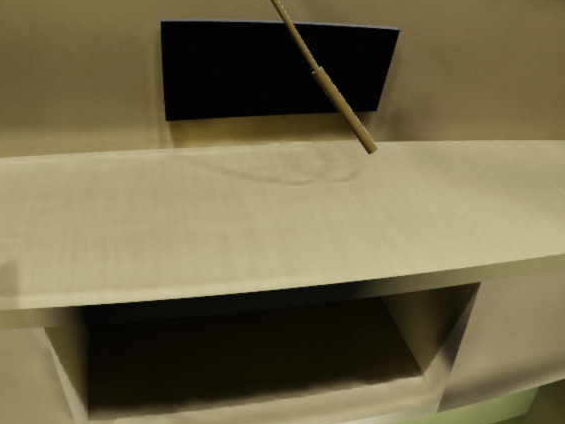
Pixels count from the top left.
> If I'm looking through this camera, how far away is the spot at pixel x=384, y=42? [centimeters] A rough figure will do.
Maybe 54 cm.
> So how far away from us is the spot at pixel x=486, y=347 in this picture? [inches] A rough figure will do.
19 in.
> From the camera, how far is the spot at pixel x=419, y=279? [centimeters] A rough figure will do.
42 cm.
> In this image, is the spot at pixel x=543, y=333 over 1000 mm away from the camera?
no
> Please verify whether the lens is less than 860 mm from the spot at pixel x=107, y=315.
yes
